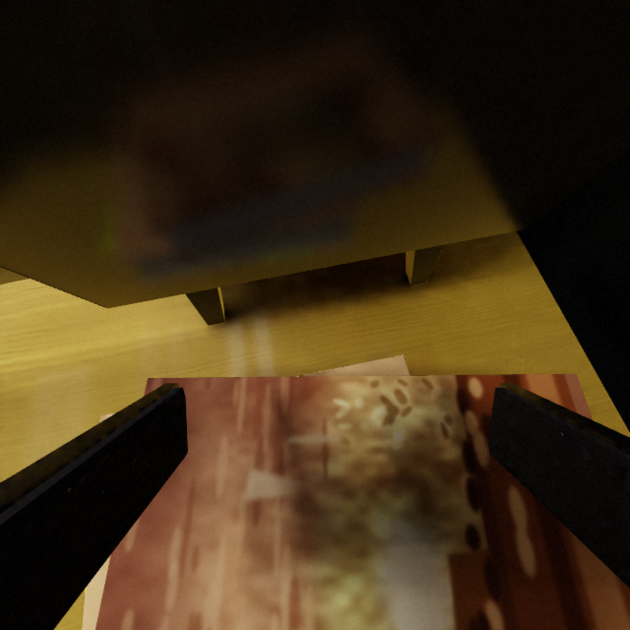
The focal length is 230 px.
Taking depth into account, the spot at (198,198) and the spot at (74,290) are 10.8 centimeters apart.
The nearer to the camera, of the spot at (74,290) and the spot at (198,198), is the spot at (198,198).
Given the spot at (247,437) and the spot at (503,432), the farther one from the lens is the spot at (247,437).
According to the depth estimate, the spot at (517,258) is 30.8 centimeters from the camera.
